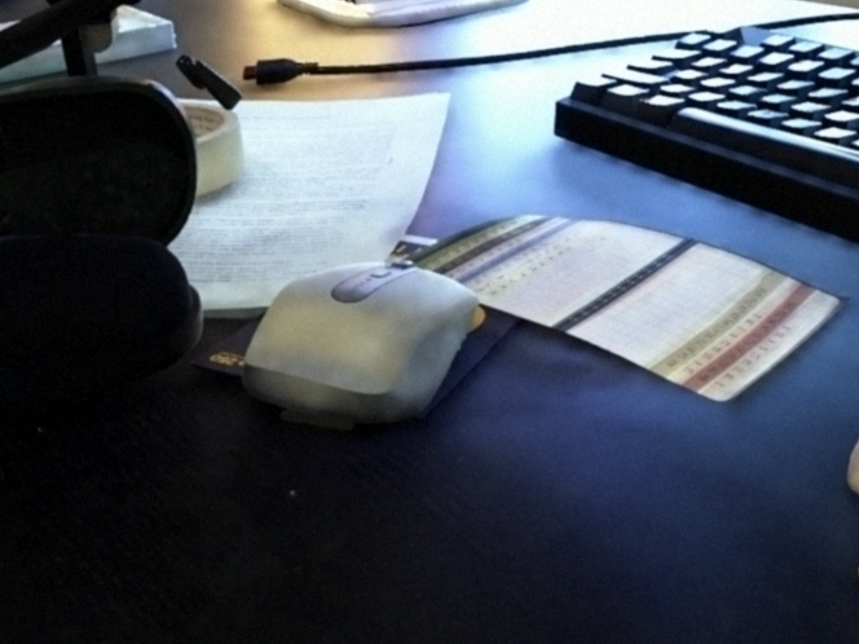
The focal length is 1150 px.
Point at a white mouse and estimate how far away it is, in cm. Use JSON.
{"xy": [333, 338], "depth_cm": 36.3}
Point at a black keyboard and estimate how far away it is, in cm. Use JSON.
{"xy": [818, 154], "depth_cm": 49.6}
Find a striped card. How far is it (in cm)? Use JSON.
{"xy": [633, 286], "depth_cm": 44.1}
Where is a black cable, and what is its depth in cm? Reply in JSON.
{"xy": [283, 70], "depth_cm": 73.5}
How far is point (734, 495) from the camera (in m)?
0.33
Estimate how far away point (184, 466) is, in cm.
35.5
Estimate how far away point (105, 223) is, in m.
0.44
